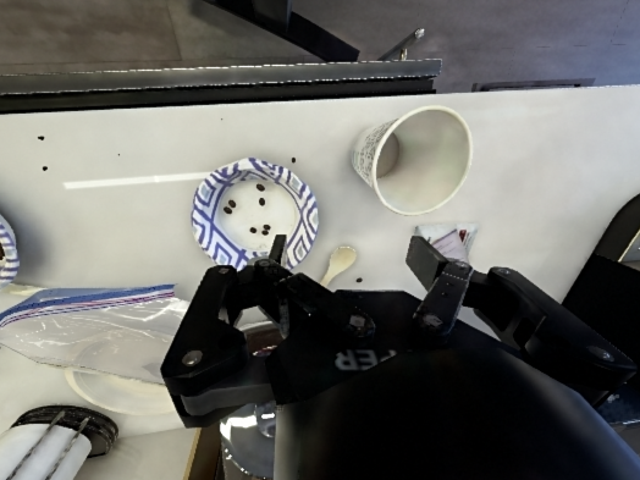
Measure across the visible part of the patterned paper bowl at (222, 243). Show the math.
Real span ≈ 14.6 cm
Opposite edges: (190, 214), (317, 214)
Span in the image = 317 − 190 = 127 px
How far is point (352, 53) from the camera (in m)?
0.82
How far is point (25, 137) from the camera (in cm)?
24.2
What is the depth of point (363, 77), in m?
0.30
